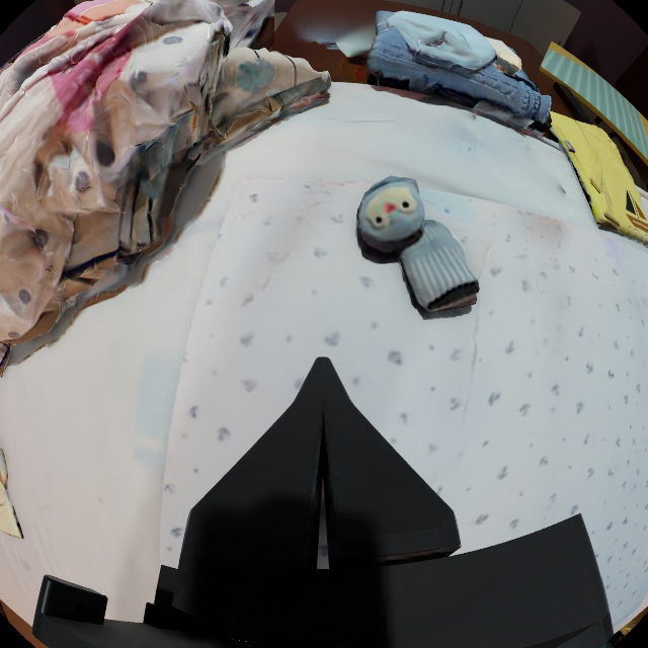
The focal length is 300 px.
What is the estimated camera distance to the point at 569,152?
23.5 centimetres

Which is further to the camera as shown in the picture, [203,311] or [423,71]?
[423,71]

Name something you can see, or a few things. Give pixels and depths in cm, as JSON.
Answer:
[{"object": "baby sock", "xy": [390, 210], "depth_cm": 17.7}, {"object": "folded denim jeans", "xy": [492, 86], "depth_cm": 21.1}, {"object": "light blue cloth", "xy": [436, 37], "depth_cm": 18.6}, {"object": "crumpled cloth", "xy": [249, 95], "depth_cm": 20.9}, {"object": "yellow folded garment", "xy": [621, 204], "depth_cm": 21.7}]

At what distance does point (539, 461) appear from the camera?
0.167m

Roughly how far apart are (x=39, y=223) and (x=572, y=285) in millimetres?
423

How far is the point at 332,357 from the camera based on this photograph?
187mm

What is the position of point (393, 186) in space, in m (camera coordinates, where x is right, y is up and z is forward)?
(0.046, 0.091, 0.181)

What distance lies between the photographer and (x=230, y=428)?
0.579 ft

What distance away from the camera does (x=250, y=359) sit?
18.7 centimetres

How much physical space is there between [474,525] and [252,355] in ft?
0.645

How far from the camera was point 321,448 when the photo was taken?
9.2 centimetres

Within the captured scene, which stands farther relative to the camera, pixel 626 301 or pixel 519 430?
pixel 626 301

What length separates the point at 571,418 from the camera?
6.83 inches

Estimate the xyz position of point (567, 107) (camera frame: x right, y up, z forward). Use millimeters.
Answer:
(423, 376, 296)

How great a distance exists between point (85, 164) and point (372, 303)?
0.199 metres

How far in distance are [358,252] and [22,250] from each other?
0.809 ft

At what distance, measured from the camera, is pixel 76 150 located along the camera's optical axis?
109 millimetres
